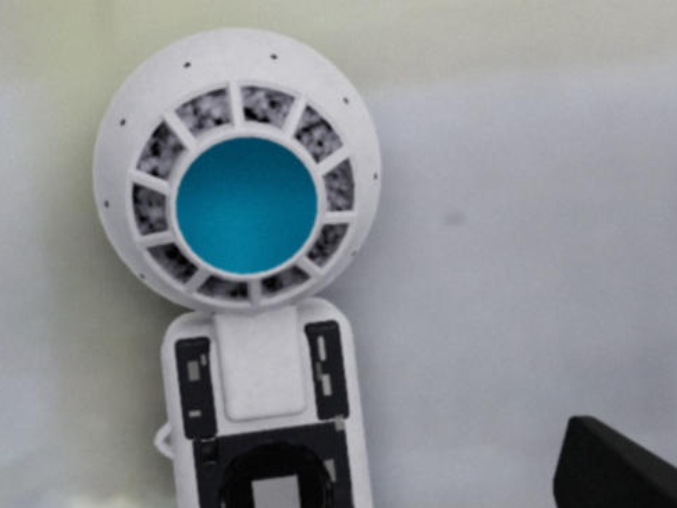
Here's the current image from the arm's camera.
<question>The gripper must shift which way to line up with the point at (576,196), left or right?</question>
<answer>right</answer>
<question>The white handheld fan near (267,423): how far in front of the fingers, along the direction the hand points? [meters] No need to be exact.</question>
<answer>0.05</answer>
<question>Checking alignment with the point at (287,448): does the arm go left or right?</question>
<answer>right</answer>
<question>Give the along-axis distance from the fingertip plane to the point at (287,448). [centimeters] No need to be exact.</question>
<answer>5</answer>
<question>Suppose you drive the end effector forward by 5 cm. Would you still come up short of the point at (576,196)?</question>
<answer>yes</answer>
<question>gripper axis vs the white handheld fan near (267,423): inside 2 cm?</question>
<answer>no</answer>
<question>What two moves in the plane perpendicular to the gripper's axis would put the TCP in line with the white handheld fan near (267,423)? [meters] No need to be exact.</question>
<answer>right 0.01 / down 0.04</answer>
